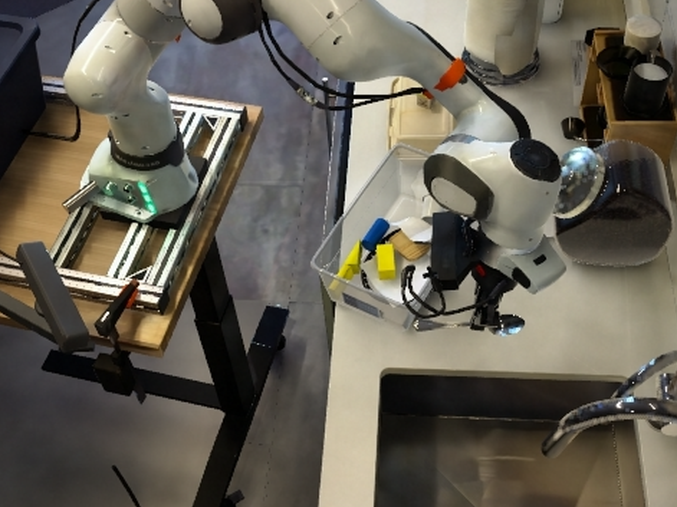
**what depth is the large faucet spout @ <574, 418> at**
It's 1.18 m away.

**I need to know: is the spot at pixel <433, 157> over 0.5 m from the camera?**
Yes

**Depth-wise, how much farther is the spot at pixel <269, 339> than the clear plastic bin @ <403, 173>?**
Close to 0.72 m.

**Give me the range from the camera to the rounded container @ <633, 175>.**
Roughly 1.59 m from the viewpoint.

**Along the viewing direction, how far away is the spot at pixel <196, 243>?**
Roughly 1.78 m.

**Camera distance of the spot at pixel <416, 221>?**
I'd estimate 1.77 m.

